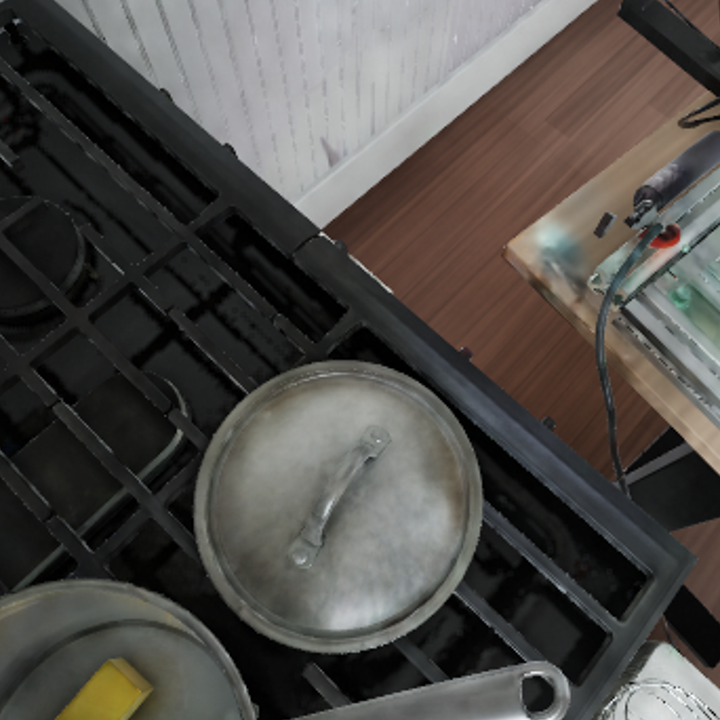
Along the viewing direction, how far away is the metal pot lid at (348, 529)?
46.4 cm

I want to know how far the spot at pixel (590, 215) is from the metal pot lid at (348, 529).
45.7 cm

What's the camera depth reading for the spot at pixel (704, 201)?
66.6 cm

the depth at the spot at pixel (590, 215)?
72.8 cm

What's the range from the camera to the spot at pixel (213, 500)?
48.7 cm

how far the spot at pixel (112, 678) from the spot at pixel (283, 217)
33.9 cm

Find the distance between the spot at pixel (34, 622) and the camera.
40.8 cm

